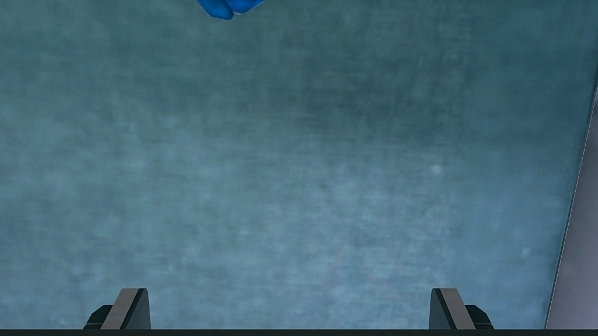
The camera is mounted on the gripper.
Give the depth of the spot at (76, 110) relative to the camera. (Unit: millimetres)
Roughly 340 millimetres from the viewpoint.

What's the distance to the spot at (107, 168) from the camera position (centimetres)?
Roughly 34.9 centimetres from the viewpoint.

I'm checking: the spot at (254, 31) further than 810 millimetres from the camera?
no

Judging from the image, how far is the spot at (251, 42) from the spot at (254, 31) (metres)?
Approximately 0.005 metres.

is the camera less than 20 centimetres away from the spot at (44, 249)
no

